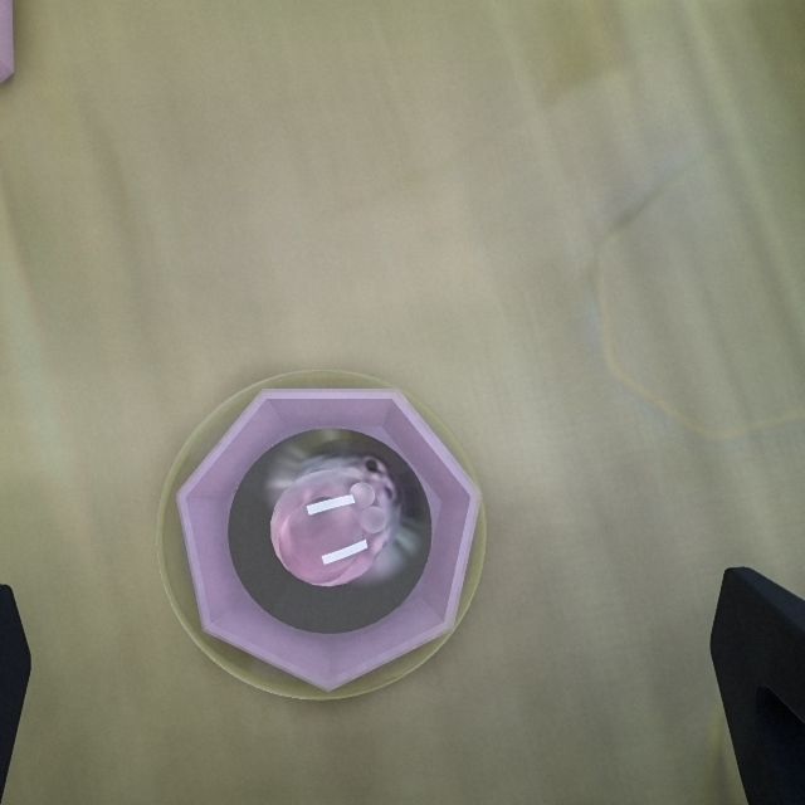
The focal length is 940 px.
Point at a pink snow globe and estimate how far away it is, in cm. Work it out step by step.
Location: (369, 577)
Opposite edges: (155, 533), (486, 533)
Span in pixels = 486 - 155 = 331 px
True span ≈ 4.1 cm
Distance from the camera = focal length × true span / span in pixels = 940 × 4.1 / 331 = 11.6 cm
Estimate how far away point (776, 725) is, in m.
0.109
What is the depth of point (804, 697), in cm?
9.7
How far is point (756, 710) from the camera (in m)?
0.110
